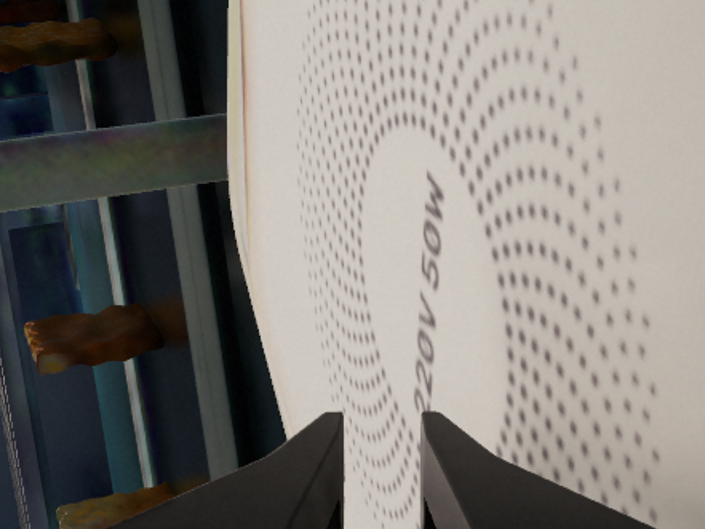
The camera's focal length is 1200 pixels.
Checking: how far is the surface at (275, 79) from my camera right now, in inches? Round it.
11 in
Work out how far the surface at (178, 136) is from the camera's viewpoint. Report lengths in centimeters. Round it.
42 cm
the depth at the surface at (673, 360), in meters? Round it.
0.14 m
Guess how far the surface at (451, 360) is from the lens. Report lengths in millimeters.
206 mm
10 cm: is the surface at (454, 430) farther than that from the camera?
yes
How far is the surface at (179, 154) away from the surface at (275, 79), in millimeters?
149 mm
